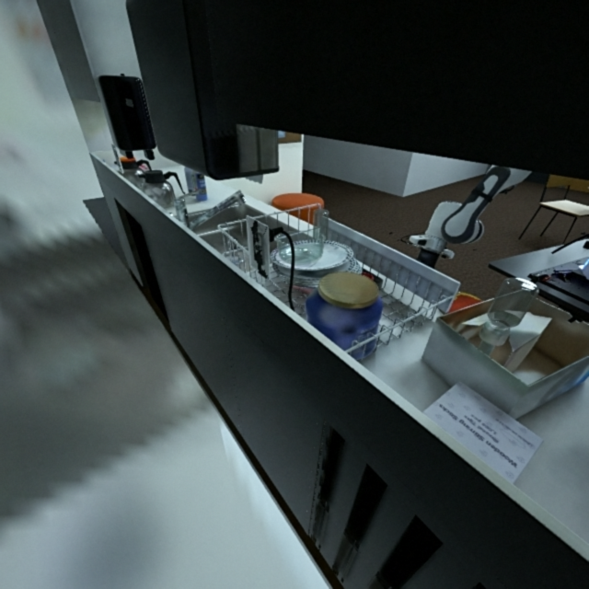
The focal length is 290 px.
<question>How far is the spot at (344, 264) from me, looking through this camera?</question>
<answer>913 mm</answer>
<question>How far is the spot at (165, 205) from me, looking through this camera?</question>
<answer>1539 mm</answer>
<question>How far is the white dish rack at pixel (433, 286) from me, looking through this camera?</question>
<answer>811 mm</answer>
<question>How far is the spot at (498, 341) from me, looking through this camera?</question>
<answer>595 mm</answer>
<question>How far is the spot at (428, 540) from me, looking through this camera?</question>
<answer>491 mm</answer>
